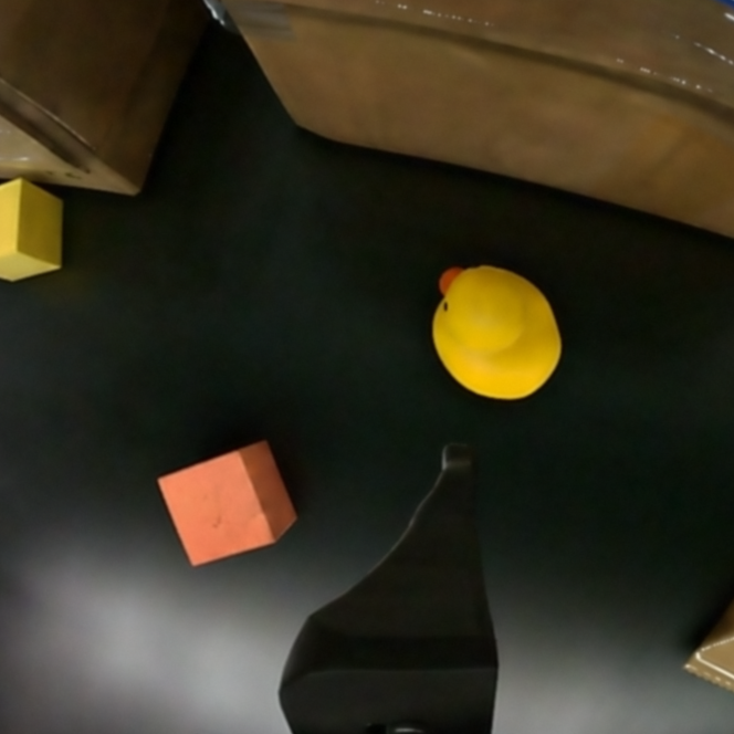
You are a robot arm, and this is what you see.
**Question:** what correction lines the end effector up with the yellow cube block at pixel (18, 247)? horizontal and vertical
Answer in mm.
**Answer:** Getting the TCP in line with the yellow cube block at pixel (18, 247) takes 219 millimetres to the left and 47 millimetres up.

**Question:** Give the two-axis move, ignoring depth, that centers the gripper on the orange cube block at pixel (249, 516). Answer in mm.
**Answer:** The sideways and vertical offset from the gripper's axis to the orange cube block at pixel (249, 516) is 107 millimetres to the left and 44 millimetres down.

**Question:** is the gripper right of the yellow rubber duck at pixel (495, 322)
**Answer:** Yes

